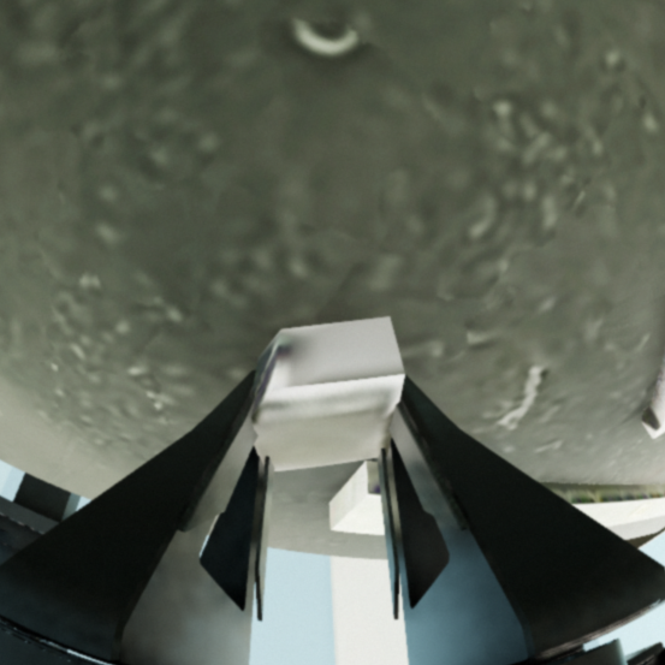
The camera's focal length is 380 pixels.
**Question:** Find the distance between pixel <279, 465> and the camera. I need it in cm. Round it. Return JSON.
**Answer:** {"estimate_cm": 10}

**Question:** What's the distance to pixel <434, 544> from the camera position in cm? Round it. Return JSON.
**Answer:** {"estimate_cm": 8}

**Question:** Which is nearer to the camera, would you say: pixel <331, 433> or pixel <361, 516>? Return JSON.
**Answer:** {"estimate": "pixel <331, 433>"}

**Question:** Distance from pixel <415, 506> to pixel <279, 465> in cm? Round it. Return JSON.
**Answer:** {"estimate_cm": 4}

**Question:** Determine whether pixel <622, 557> is positioned farther from the camera than pixel <51, 492>. Return JSON.
**Answer:** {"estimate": false}

